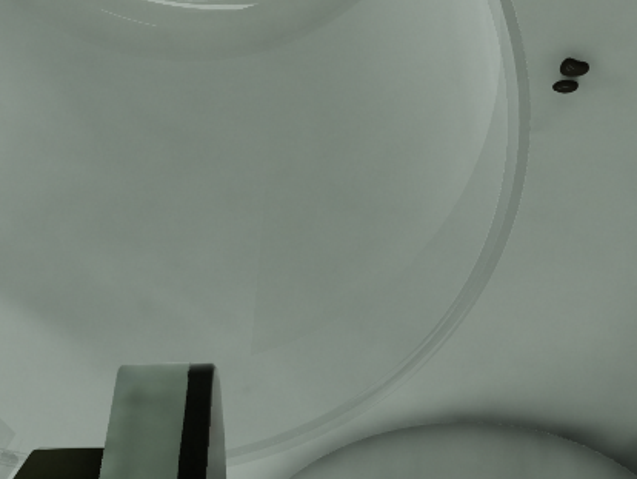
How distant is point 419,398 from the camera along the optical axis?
287 millimetres

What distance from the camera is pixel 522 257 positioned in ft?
0.89

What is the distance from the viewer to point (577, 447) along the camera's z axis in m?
0.29

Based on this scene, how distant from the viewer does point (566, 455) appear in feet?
0.94

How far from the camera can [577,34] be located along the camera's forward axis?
0.820 feet

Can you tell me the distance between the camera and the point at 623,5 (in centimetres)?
24.7

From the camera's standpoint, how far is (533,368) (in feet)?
0.93
